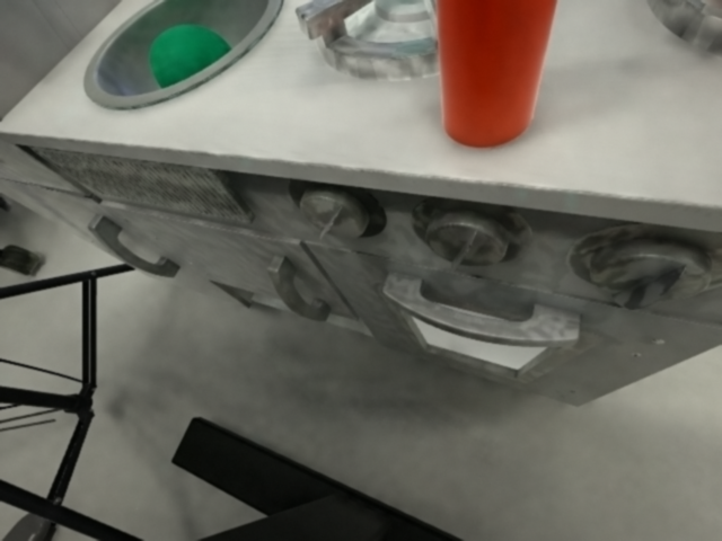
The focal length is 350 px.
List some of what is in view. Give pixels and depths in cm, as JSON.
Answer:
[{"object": "toy kitchen cabinet door", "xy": [230, 253], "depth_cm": 34.3}, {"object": "stove knob", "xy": [465, 237], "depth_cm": 16.5}]

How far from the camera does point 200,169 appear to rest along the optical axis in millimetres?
205

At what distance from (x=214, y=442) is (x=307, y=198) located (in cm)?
49.8

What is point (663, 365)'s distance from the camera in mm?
230

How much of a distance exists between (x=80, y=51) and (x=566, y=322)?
0.434 m

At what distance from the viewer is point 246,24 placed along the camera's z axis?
30.9 centimetres

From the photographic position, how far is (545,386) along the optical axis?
1.245ft

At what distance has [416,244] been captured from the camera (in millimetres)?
207

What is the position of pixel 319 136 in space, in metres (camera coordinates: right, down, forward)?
(-0.020, -0.065, 0.169)

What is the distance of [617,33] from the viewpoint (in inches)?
5.96

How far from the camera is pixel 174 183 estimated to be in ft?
0.777

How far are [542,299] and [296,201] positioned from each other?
0.521 feet

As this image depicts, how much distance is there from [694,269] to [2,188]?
0.674m

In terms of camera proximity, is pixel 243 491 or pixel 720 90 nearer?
pixel 720 90

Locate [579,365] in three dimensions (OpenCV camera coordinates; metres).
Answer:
(0.179, 0.078, 0.286)

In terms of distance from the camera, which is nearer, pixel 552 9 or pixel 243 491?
pixel 552 9

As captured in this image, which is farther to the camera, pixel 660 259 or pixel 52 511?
pixel 52 511

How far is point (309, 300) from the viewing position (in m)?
0.402
